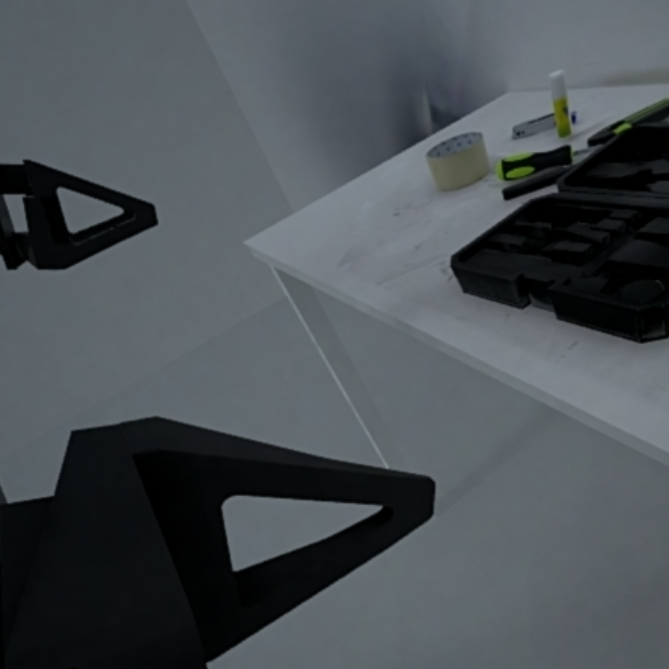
<question>Compare the large beige packing tape roll at 452,163 with the surface at 119,598: which one is closer to the camera?</question>
<answer>the surface at 119,598</answer>
<question>distance camera the surface at 544,276
Use centimeters.</question>
<answer>46.0 cm</answer>
<question>How far off is the surface at 324,467 from whoever took this picture (centimeters)?</question>
<answer>13.8 cm</answer>
<question>What is the depth value of the surface at 576,303 (centimeters)?</question>
<answer>42.1 cm</answer>
<question>depth of the surface at 626,174 relative to the surface at 265,617, how much more
Use centimeters.</question>
<answer>43.3 cm</answer>
<question>I want to know how far the surface at 128,665 is from the camera. Use centimeters.</question>
<answer>7.3 cm</answer>
